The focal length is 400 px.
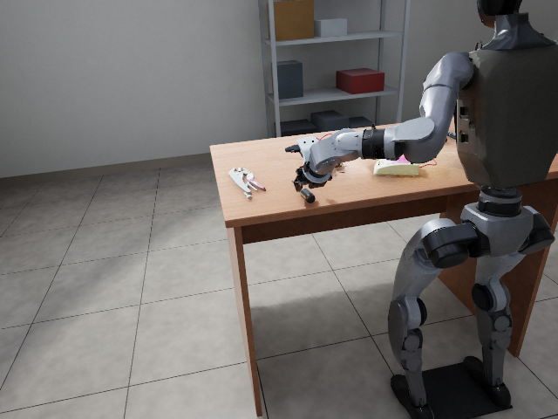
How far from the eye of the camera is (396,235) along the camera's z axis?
2.256 m

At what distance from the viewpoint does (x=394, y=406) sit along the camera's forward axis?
131.2 cm

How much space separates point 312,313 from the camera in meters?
1.725

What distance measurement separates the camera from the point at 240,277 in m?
1.056

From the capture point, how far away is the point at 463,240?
944mm

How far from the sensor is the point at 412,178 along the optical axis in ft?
3.603

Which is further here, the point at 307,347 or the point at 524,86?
the point at 307,347

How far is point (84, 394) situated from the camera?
142.1cm

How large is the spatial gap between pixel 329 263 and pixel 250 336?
3.165 feet

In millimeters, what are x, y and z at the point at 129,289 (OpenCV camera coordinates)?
(-721, 385, 1952)

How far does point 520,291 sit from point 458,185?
60.2cm

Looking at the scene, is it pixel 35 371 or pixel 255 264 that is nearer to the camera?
pixel 35 371

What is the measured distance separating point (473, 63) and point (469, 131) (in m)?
0.139

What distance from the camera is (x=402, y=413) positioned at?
1288 mm

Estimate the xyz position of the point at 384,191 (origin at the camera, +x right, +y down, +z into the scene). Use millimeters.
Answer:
(269, -46, 1034)

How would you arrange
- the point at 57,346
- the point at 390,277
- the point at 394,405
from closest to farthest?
the point at 394,405 → the point at 57,346 → the point at 390,277

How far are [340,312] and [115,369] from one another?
911 mm
